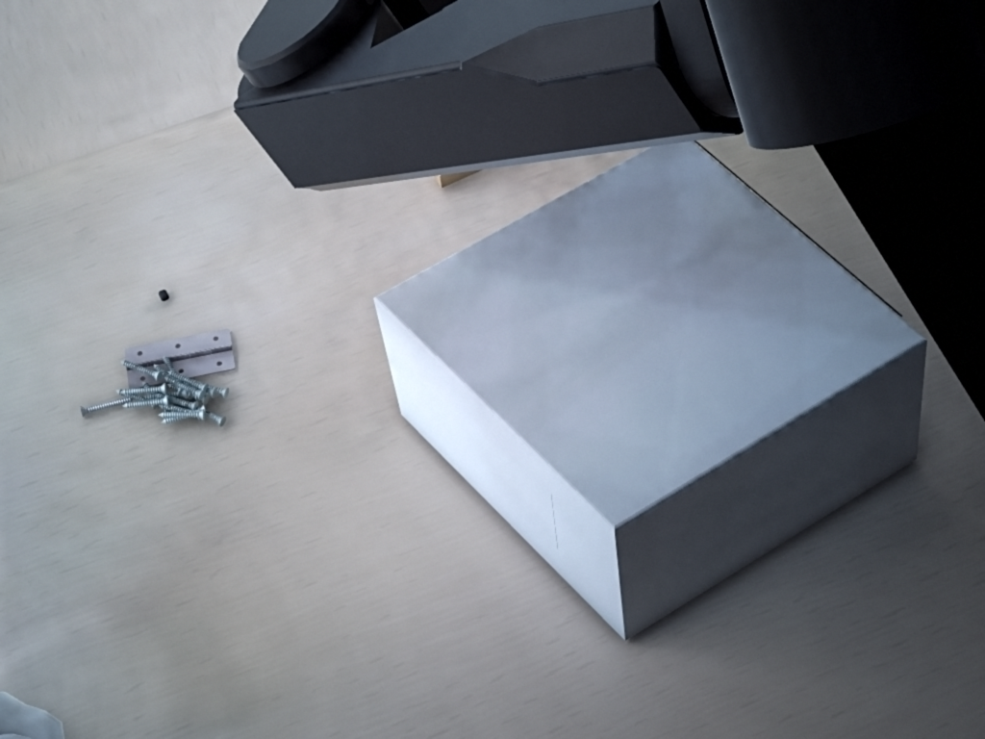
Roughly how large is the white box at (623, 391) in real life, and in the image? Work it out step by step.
Real size ≈ 26.5 cm
Edges: (472, 486), (835, 259)
Apparent size = √((835 − 472)² + (486 − 259)²) = 428 px
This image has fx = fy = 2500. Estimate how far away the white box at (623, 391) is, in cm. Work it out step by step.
Depth = focal length × real size ÷ apparent size = 2500 × 26.5 ÷ 428 = 154.8 cm
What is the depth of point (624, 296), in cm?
150.0
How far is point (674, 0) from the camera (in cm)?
119.6
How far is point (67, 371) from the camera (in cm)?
166.7
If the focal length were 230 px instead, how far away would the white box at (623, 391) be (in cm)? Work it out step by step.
Depth = focal length × real size ÷ apparent size = 230 × 26.5 ÷ 428 = 14.2 cm
